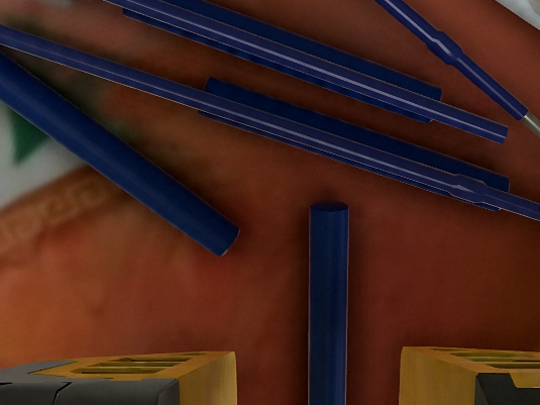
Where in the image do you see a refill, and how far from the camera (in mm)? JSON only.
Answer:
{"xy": [224, 33], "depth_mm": 167}

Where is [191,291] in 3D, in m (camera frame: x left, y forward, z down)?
(0.014, 0.189, 0.016)

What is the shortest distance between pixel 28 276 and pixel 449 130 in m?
0.080

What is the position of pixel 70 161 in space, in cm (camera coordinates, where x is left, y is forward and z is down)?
(3.5, 18.3, -0.7)

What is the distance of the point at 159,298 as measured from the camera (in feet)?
0.621

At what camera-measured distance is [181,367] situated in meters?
0.135

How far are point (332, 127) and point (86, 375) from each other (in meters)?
0.069

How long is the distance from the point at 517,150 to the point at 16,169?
0.088 m

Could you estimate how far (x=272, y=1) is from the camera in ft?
0.572

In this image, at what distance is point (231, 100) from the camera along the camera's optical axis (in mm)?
173

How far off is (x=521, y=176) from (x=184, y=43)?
0.207 ft

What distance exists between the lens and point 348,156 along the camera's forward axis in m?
0.172

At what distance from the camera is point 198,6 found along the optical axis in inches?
6.66

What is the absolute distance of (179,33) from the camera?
17.1cm

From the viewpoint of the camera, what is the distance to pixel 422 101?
16.9 cm
